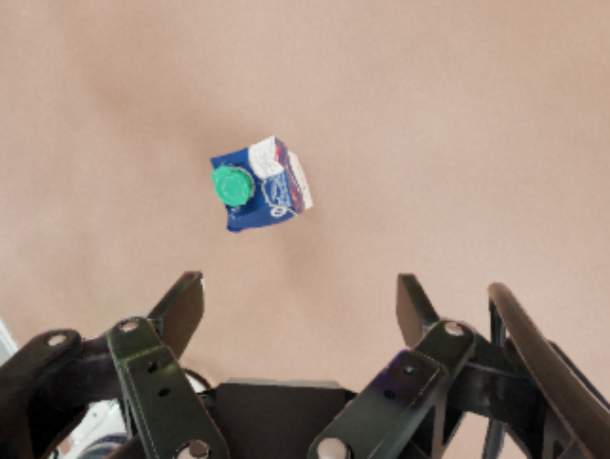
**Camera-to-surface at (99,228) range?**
52.6 centimetres.

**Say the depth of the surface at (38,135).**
51.4 centimetres.

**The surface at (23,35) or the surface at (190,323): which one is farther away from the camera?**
The surface at (23,35).

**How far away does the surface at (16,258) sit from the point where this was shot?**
54.7 centimetres.

